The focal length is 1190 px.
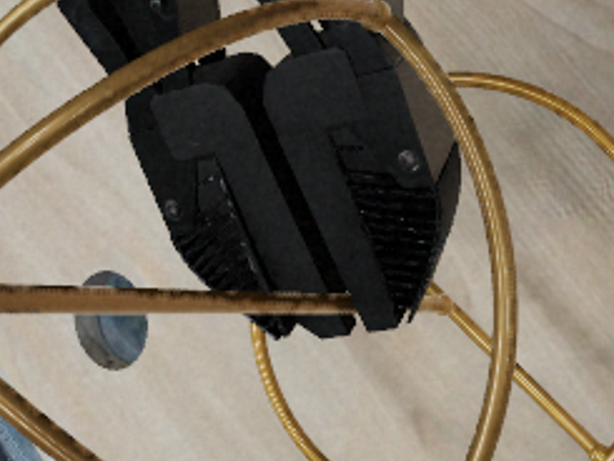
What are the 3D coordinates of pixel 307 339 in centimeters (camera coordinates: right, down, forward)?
(0.0, 4.7, 51.2)

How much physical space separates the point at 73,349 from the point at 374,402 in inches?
6.86

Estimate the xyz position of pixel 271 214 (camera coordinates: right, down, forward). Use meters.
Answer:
(-0.010, -0.004, 0.329)

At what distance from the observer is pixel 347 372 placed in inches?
19.75

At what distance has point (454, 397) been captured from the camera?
18.66 inches

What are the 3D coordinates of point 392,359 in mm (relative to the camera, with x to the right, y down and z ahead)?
(35, 53, 489)

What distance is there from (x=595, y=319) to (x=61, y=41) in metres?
0.295

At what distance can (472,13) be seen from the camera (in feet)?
1.499

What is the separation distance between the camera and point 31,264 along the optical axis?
60.4cm

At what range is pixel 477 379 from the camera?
46.8 cm

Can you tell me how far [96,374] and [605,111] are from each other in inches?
11.22

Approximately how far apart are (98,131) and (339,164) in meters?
0.284

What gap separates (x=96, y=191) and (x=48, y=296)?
361 millimetres

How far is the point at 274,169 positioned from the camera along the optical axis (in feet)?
1.059

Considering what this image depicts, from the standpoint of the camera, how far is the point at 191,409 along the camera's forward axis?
552 mm

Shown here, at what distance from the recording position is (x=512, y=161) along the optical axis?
45.2 centimetres

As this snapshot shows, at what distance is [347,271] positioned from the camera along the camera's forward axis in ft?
1.090
